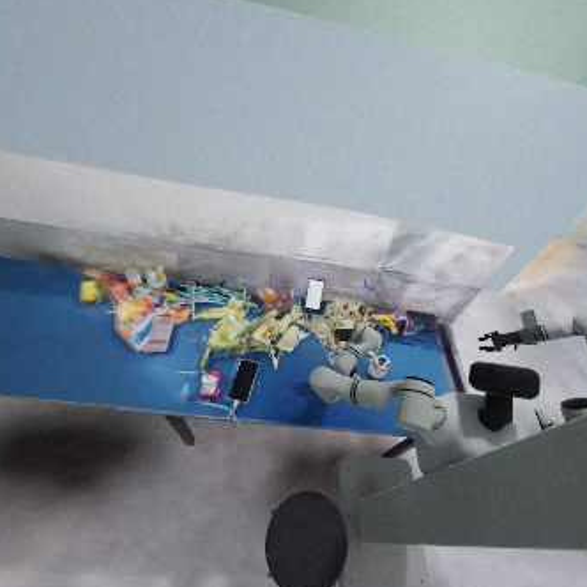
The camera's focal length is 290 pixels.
I want to know how far the black phone at pixel 246,379 is from the camera. (Unit: millimeters)
Answer: 1135 mm
What depth would a depth sensor at the camera report for the spot at pixel 554,540? (Unit: millimeters)
Answer: 382 mm
Is the spot at pixel 303,573 set back farther from the camera than the spot at pixel 508,430? True or false?
Answer: true
